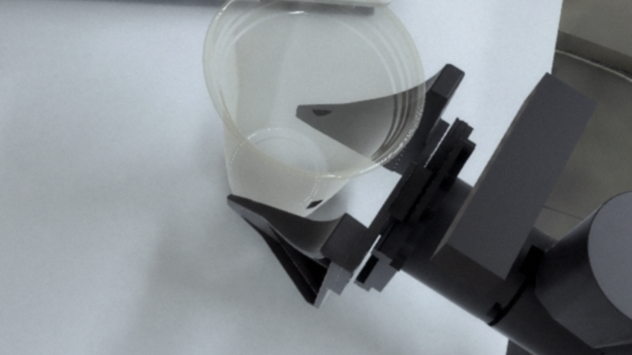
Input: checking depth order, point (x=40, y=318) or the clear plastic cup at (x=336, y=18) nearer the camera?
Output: the clear plastic cup at (x=336, y=18)
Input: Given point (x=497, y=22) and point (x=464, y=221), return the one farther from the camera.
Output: point (x=497, y=22)
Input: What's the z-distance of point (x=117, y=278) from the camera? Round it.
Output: about 17 inches
